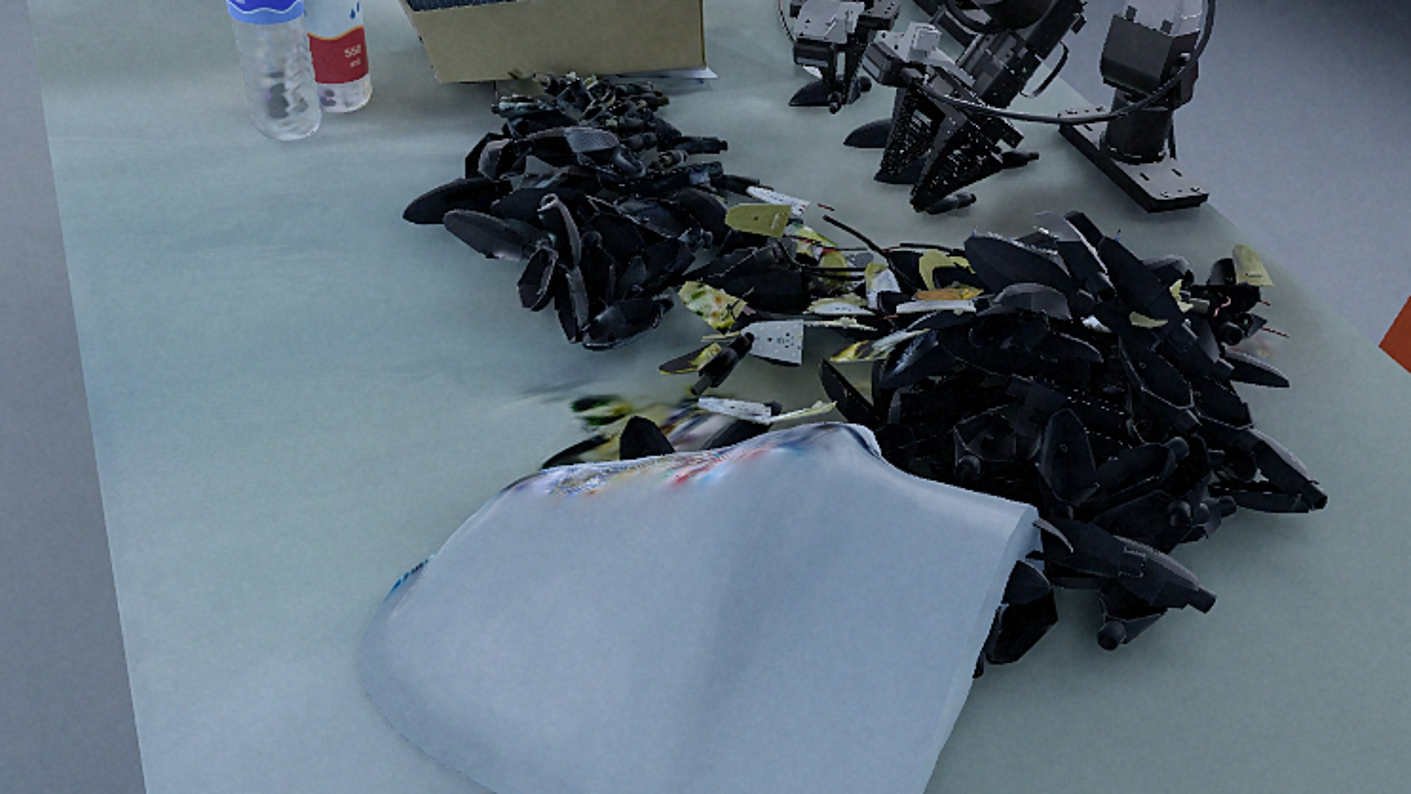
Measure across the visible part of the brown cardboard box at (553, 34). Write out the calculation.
Real size ≈ 28.9 cm
Edges: (421, 44), (704, 23)
Apparent size = √((704 - 421)² + (44 - 23)²) = 284 px
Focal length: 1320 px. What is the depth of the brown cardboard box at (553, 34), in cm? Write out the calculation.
Depth = focal length × real size / apparent size = 1320 × 28.9 / 284 = 134.3 cm
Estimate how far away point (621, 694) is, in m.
0.728
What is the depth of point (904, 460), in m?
0.914
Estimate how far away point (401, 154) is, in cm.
125.7
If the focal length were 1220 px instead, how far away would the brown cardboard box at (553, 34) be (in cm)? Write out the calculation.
Depth = focal length × real size / apparent size = 1220 × 28.9 / 284 = 124.1 cm
